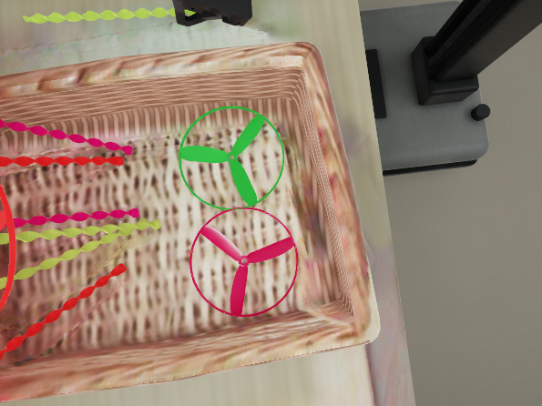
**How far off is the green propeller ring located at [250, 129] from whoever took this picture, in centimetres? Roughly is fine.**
43 cm.

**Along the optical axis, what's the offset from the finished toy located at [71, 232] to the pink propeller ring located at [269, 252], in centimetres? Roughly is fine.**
7 cm.

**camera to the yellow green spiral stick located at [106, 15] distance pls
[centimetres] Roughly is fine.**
39 cm.

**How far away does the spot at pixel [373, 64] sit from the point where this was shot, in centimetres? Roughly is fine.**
98 cm.

